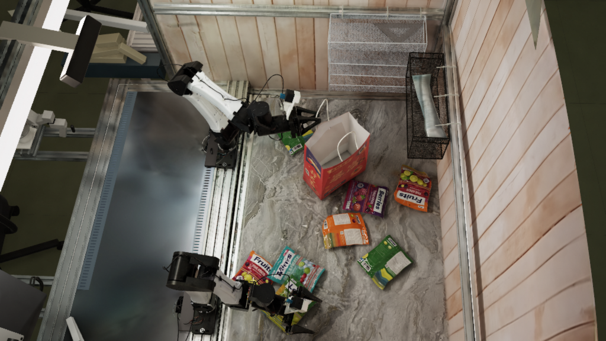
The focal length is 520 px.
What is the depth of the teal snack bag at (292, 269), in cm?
179.1
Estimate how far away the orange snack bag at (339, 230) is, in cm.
185.0
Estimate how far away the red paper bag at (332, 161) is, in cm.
187.0
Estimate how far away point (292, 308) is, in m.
1.503
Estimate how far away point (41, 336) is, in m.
1.715
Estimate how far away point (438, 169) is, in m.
1.912
